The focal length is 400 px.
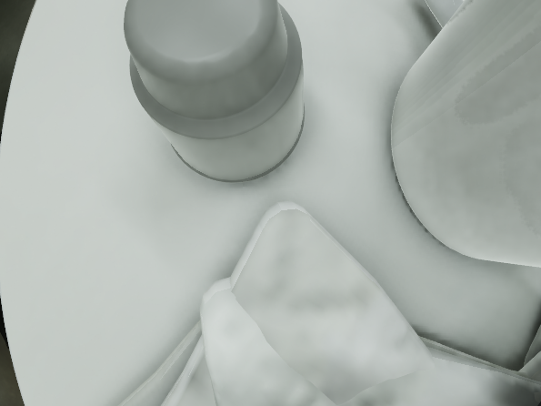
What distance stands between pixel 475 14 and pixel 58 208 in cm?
14.0

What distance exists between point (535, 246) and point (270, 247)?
62 mm

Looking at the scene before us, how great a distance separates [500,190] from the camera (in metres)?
0.07

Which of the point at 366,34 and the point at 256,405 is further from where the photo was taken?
the point at 366,34

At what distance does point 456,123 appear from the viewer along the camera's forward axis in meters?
0.08

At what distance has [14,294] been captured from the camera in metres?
0.13

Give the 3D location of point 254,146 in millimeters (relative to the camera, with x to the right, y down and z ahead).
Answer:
(-4, -13, 92)

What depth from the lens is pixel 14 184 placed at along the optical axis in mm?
130

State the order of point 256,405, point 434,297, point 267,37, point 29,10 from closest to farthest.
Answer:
point 267,37 → point 256,405 → point 434,297 → point 29,10

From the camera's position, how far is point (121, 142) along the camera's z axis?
13.0 centimetres

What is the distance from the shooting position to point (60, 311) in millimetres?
127

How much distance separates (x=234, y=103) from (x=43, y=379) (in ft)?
0.43

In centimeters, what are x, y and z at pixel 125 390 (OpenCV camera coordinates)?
(-5.0, 6.9, 12.5)

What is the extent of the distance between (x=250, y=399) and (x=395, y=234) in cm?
7.0

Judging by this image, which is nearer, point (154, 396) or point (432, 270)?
point (154, 396)

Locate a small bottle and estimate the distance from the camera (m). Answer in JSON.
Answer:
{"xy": [186, 59], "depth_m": 0.059}

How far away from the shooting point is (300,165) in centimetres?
13.0

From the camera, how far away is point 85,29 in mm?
133
